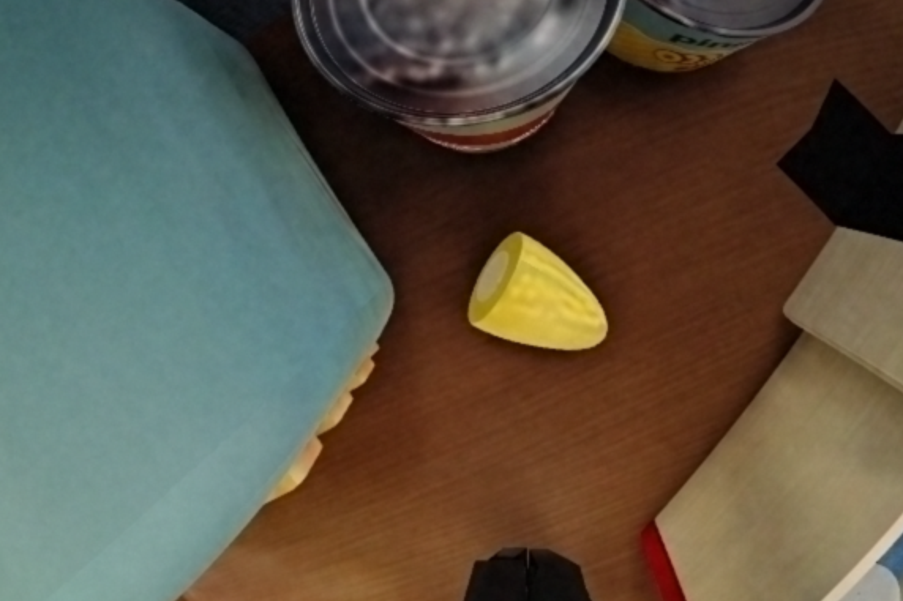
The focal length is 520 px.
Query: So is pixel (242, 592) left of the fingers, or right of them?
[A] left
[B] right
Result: A
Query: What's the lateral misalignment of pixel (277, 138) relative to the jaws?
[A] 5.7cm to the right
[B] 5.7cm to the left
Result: B
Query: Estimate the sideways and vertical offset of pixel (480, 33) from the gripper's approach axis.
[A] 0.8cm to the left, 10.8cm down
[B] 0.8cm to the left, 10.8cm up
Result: B
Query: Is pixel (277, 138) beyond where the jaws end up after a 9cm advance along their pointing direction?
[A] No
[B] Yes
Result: A
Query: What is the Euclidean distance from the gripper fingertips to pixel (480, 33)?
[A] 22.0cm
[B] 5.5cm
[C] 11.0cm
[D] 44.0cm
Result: C
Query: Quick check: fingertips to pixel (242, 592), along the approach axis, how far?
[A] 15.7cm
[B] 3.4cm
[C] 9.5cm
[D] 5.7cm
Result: D
